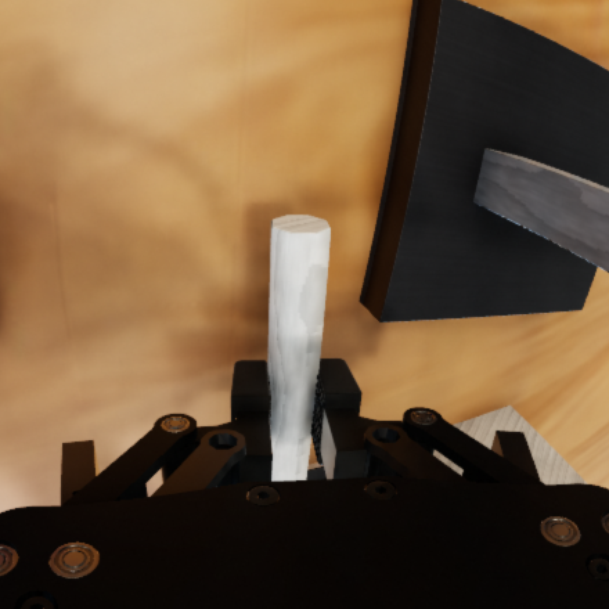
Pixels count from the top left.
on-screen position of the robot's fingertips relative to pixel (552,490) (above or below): above
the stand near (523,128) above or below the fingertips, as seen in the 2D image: above
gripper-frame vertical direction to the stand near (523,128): up
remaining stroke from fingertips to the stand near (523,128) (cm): 1.0
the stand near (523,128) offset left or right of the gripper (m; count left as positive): -0.060
